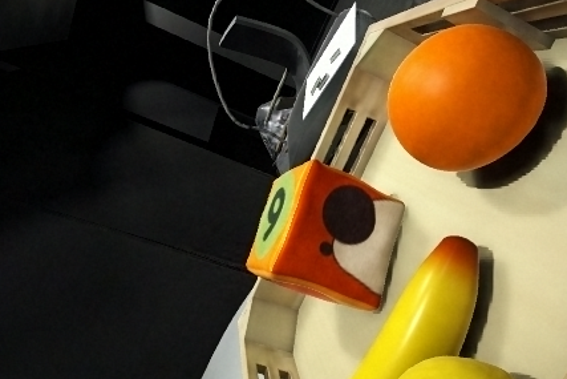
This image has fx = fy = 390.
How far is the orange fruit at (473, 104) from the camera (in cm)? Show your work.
True size ≈ 6.2 cm
Edge pixels: (416, 47), (515, 146)
Size in the image = sqrt((515 - 416)^2 + (146 - 47)^2) = 140 px
Depth = focal length * true size / size in the image = 390 * 6.2 / 140 = 17.3 cm
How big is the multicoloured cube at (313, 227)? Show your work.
True size ≈ 9.5 cm
Edge pixels: (263, 211), (391, 252)
Size in the image = sqrt((391 - 263)^2 + (252 - 211)^2) = 134 px
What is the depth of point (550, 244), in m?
0.16
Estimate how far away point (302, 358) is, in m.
0.34
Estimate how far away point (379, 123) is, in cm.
34.7
